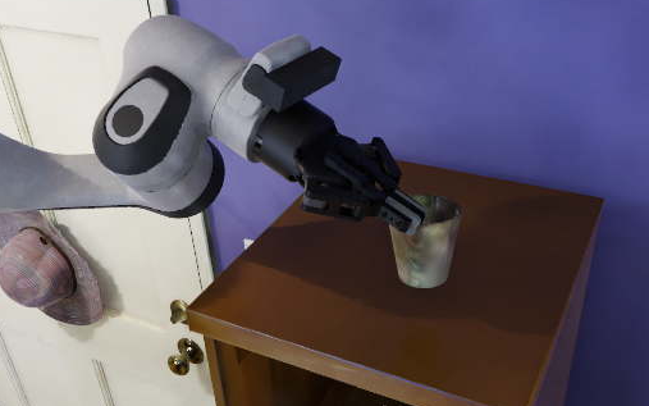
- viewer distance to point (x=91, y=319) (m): 1.680
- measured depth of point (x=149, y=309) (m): 1.595
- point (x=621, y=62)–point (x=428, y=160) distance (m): 0.297
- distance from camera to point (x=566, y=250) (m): 0.833
